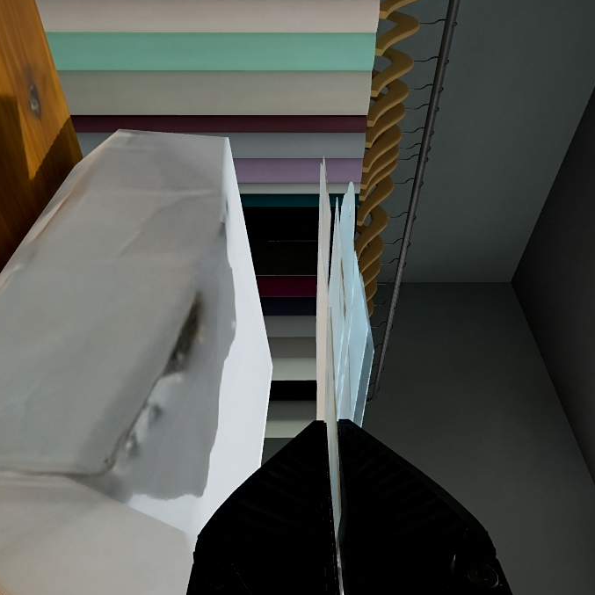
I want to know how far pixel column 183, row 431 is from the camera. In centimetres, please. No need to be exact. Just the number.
27

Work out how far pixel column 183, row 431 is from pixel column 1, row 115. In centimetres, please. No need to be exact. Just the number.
22

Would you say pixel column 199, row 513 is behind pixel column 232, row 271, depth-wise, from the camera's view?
no

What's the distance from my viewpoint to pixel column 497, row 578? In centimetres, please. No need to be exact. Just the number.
8

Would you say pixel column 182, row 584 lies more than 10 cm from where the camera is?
yes

